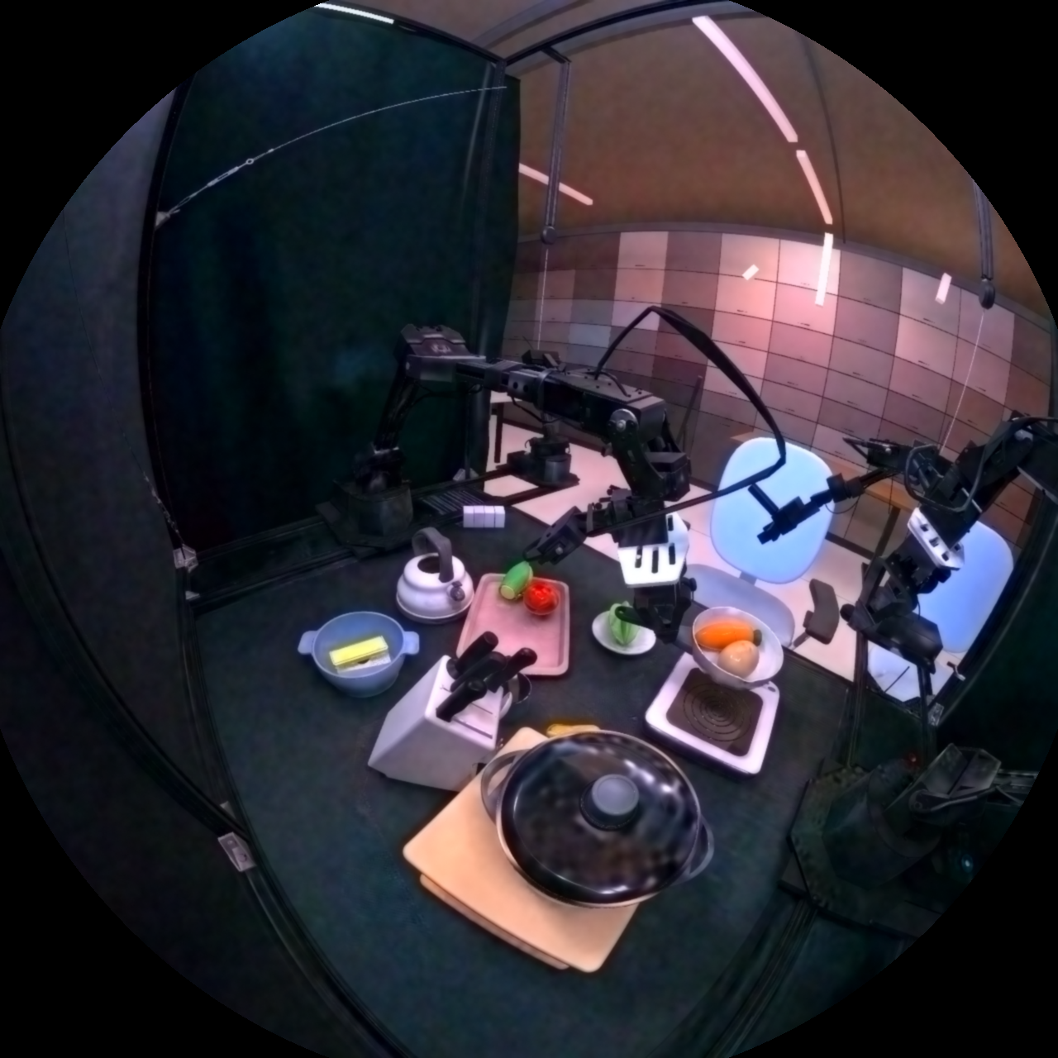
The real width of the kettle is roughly eleven centimetres.
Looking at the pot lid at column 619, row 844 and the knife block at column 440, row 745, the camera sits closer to the pot lid.
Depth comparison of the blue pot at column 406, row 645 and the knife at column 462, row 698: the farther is the blue pot.
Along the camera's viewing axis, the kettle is fifty-four centimetres out.
